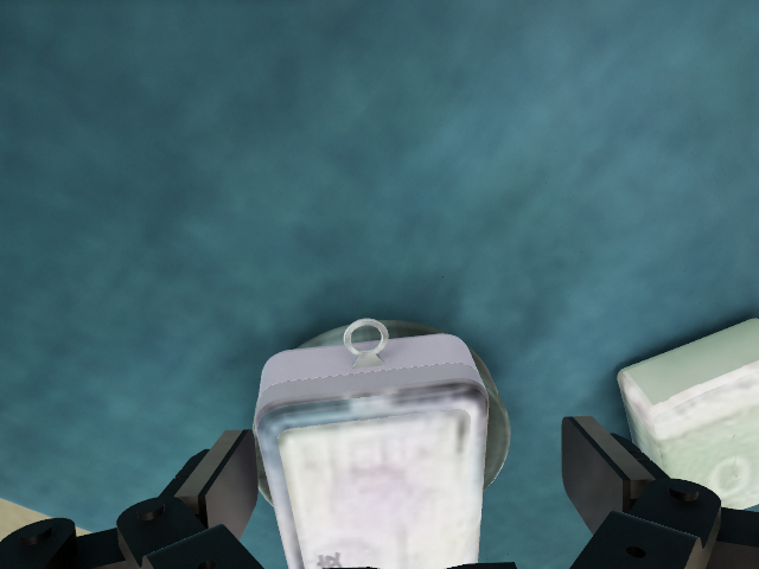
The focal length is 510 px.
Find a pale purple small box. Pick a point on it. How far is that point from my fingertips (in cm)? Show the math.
Where the fingertips would meet: at (407, 446), depth: about 14.9 cm
Pale purple small box: at (335, 451), depth: about 13.4 cm
Ahead = object depth - fingertip depth = 13.4 - 14.9 = -1.5 cm
Right of the fingertips: about -2.0 cm
Down from the fingertips: about -0.3 cm
Total distance = sqrt(ahead^2 + right^2 + down^2) = sqrt((-1.5)^2 + (-2.0)^2 + (-0.3)^2) = 2.5 cm
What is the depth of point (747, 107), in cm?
14.5
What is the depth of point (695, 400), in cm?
16.6
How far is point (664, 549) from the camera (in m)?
0.073
